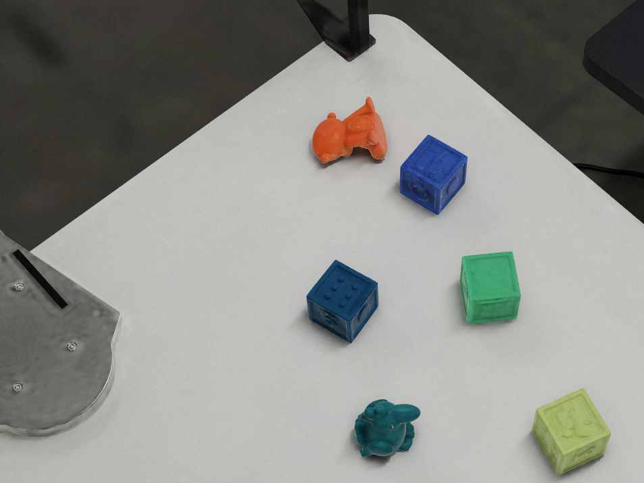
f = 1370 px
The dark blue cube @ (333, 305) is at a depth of one hundred forty-two centimetres.
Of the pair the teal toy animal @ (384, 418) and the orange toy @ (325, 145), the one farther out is the orange toy.
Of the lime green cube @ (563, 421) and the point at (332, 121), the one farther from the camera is the point at (332, 121).
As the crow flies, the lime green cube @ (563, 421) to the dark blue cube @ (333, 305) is twenty-six centimetres.
